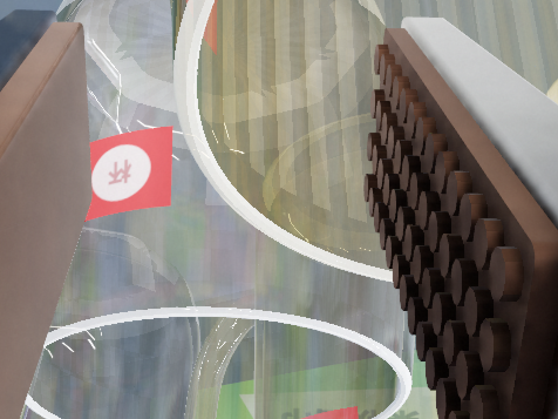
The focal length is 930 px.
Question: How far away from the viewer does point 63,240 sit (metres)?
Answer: 0.085

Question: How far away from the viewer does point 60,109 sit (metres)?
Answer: 0.083

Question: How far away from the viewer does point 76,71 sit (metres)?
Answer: 0.092

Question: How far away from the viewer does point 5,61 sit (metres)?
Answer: 0.078

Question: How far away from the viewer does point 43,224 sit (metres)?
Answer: 0.076

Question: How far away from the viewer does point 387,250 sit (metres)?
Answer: 0.089

